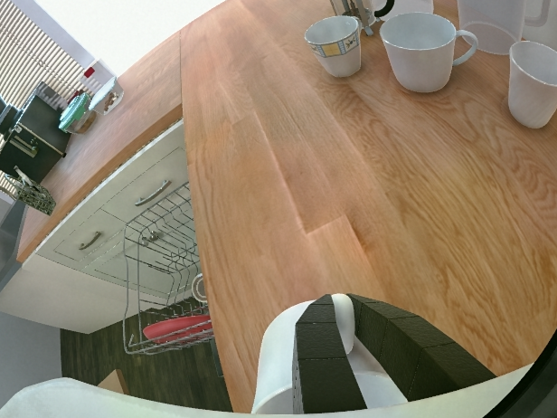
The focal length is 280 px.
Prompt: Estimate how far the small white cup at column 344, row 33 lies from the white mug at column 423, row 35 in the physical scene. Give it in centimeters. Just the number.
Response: 12.9

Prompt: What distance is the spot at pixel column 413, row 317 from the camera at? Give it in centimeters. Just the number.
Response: 10.8

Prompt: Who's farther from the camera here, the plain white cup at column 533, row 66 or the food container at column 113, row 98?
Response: food container

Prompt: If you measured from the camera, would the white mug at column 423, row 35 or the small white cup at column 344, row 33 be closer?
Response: white mug

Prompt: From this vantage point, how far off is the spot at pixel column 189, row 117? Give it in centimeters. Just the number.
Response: 54.4

